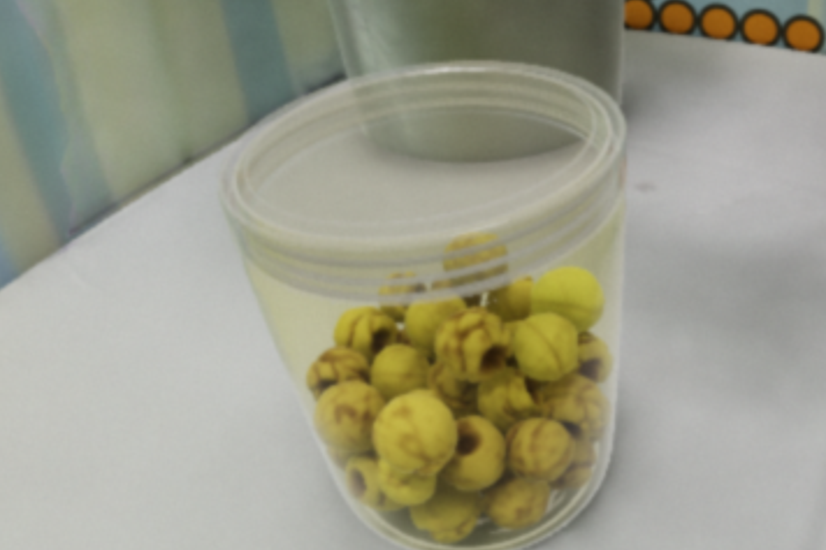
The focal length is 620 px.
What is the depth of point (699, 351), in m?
0.235
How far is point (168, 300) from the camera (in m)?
0.295
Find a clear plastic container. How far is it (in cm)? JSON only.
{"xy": [388, 198], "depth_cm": 12.0}
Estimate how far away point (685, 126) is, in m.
0.412
